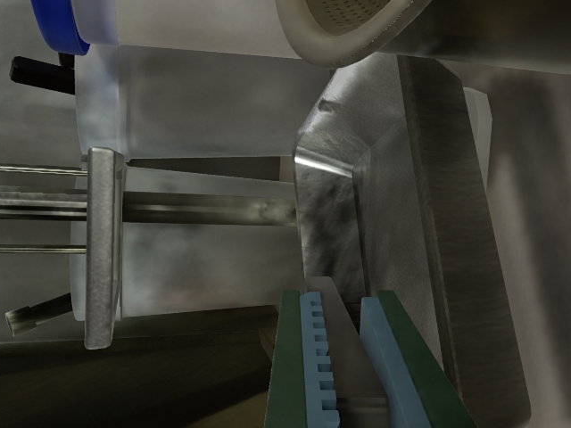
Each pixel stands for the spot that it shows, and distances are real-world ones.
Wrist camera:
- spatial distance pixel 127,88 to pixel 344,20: 0.273 metres.
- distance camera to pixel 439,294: 0.199 metres.
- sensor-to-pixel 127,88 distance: 0.411 metres.
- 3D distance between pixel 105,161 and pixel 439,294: 0.178 metres.
